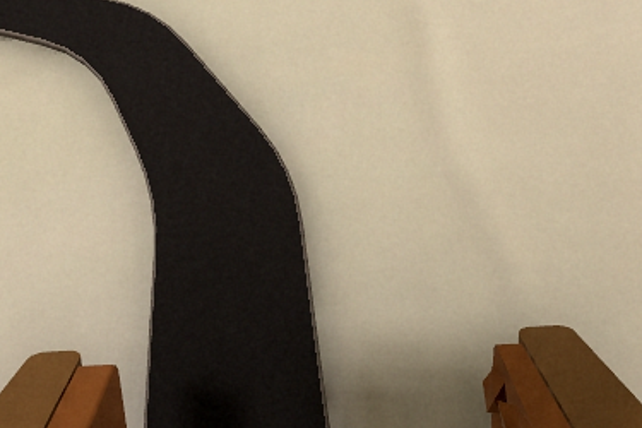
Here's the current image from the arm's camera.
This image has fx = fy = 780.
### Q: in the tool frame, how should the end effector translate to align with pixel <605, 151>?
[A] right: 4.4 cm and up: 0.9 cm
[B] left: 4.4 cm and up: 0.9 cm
A

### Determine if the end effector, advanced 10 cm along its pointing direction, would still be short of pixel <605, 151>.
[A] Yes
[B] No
B

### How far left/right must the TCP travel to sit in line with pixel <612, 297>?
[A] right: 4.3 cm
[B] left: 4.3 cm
A

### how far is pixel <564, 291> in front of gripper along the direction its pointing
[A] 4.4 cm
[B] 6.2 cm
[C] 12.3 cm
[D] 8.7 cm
A

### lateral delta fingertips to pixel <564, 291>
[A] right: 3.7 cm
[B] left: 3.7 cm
A

